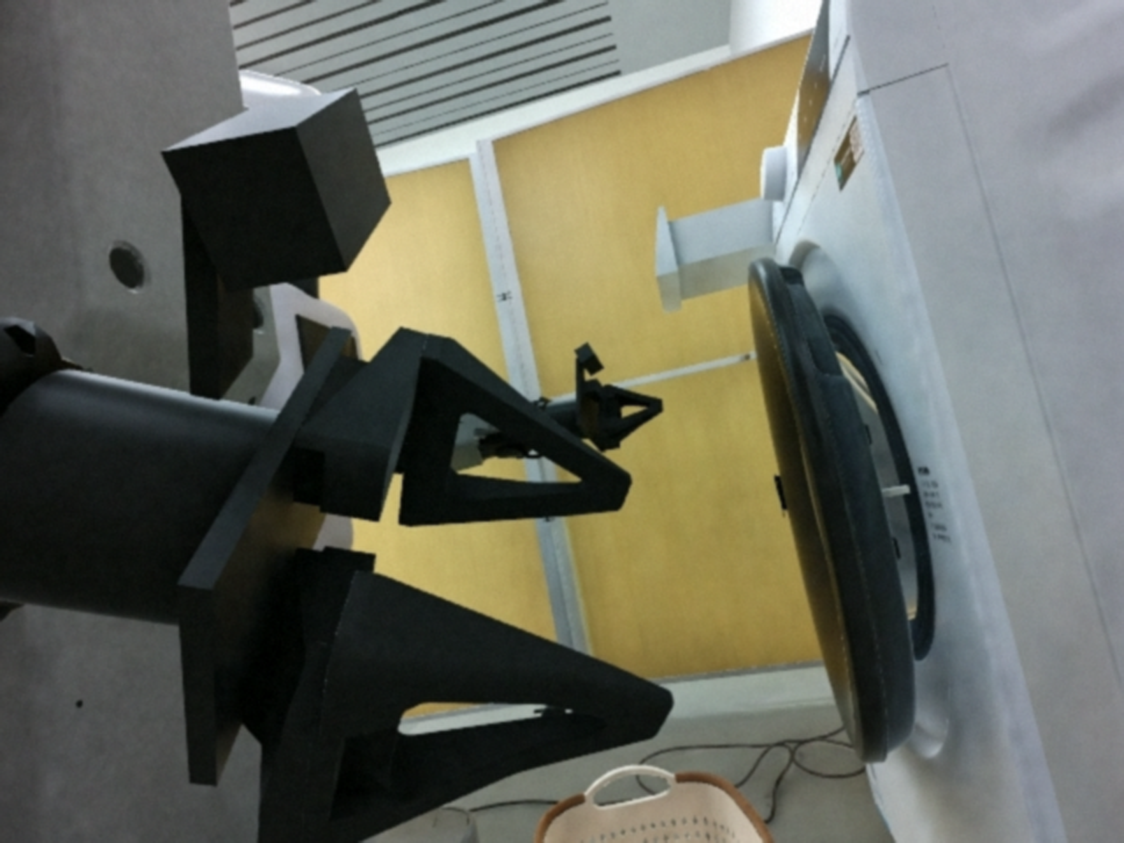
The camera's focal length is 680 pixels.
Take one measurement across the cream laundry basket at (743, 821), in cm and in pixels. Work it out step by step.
Actual size ≈ 23.3 cm
Opposite edges: (554, 804), (751, 804)
Size in pixels = 751 − 554 = 197 px
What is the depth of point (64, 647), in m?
0.384
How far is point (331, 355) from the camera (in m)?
0.188
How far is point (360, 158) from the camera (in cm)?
13.5
